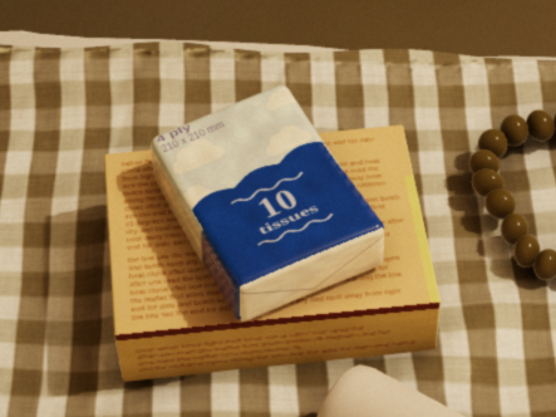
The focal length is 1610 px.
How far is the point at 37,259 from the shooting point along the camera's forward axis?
57.4 centimetres

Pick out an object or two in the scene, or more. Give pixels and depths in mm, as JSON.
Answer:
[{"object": "blue-white pocket tissue pack", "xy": [246, 157], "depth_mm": 530}]

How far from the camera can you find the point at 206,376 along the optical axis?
535 mm

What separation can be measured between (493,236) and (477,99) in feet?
0.214

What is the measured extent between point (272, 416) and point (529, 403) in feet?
0.276

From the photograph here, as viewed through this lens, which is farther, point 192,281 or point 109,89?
point 109,89

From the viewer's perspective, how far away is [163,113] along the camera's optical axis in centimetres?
60.8

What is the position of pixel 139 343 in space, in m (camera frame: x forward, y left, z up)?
(0.518, 0.044, -0.043)

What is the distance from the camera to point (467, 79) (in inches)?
24.24

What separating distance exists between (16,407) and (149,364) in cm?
4.7

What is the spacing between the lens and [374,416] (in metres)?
0.484

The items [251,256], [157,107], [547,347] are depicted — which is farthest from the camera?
[157,107]

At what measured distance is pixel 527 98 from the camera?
0.610 meters

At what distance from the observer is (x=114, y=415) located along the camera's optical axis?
0.528 meters

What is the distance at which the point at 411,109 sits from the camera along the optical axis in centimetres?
60.9

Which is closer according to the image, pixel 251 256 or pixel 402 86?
pixel 251 256

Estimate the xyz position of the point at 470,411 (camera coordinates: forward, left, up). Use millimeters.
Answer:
(526, -63, -66)
